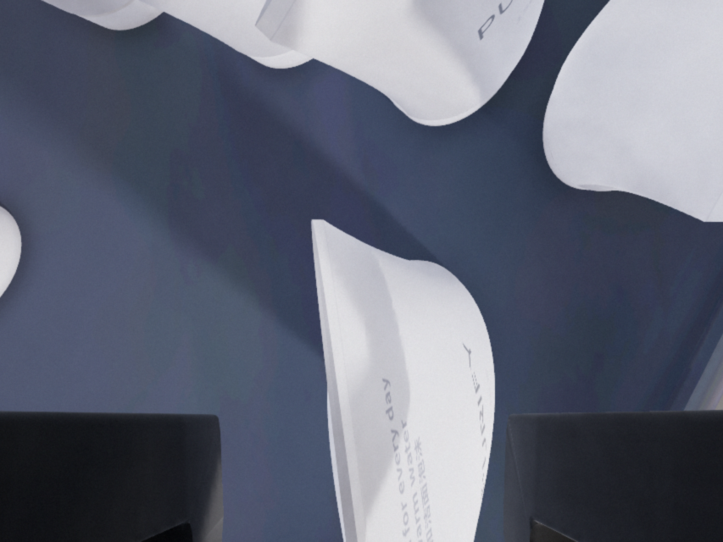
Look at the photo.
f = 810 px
The large white tube located at x=384, y=440 is how far from the camera? -> roughly 96 mm
How far away from the viewer does point x=380, y=304 sit? -> roughly 103 mm
Determine the distance from point x=671, y=130 to the large white tube located at x=384, y=440. -> roughly 54 mm
What's the distance from my viewpoint to point x=148, y=439? -> roughly 64 mm
Which lies at the greater depth: point x=642, y=133 or point x=563, y=126? -> point x=563, y=126
What's the spatial distance between point x=637, y=84 and point x=686, y=120? -> roughly 26 mm
Which is farther out, point x=637, y=84 or point x=686, y=120? -> point x=637, y=84
what is distance of point x=671, y=130 to the camera -> roughly 103 mm
